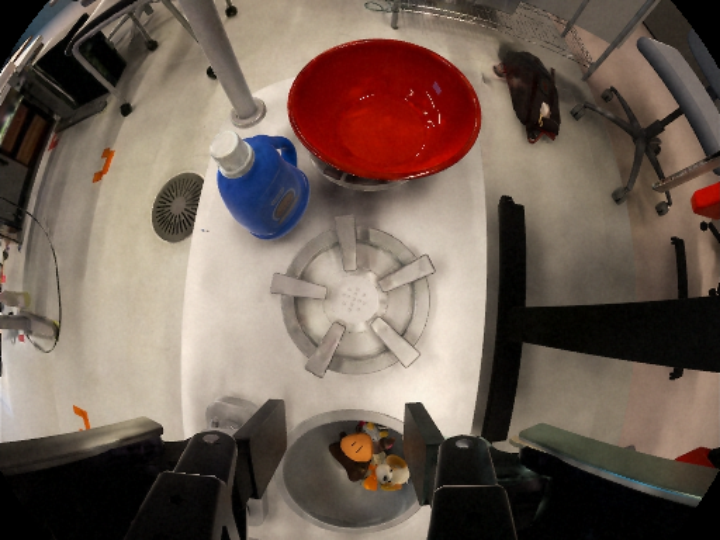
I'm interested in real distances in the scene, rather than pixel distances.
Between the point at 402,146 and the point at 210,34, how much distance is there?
201 millimetres

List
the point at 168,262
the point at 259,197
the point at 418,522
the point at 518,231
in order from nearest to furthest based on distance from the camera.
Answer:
the point at 259,197 → the point at 418,522 → the point at 518,231 → the point at 168,262

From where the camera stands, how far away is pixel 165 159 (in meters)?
0.74

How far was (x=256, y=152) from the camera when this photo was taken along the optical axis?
0.535ft

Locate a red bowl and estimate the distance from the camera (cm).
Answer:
[388, 100], 25.0 cm

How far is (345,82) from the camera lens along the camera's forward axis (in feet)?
0.77

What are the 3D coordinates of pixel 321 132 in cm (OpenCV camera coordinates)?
(-3.4, -12.1, 23.0)

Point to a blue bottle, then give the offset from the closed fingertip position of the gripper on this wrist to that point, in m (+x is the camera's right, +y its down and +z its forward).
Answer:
[267,196], offset (-0.058, -0.111, 0.086)

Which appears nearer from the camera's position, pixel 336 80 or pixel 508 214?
pixel 336 80

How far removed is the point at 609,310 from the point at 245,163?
0.47 meters

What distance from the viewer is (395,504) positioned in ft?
0.79

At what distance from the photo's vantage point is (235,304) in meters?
0.25

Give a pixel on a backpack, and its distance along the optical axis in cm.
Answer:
(536, 92), 68.6 cm

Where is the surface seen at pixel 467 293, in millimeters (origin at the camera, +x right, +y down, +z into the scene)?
(101, 22, 253)

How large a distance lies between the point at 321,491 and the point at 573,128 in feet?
4.15

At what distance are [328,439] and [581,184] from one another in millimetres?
1028

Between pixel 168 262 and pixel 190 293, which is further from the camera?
pixel 168 262

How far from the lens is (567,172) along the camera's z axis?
73.5cm

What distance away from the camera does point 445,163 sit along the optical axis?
0.19 m

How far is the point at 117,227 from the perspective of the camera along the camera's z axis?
28.17 inches
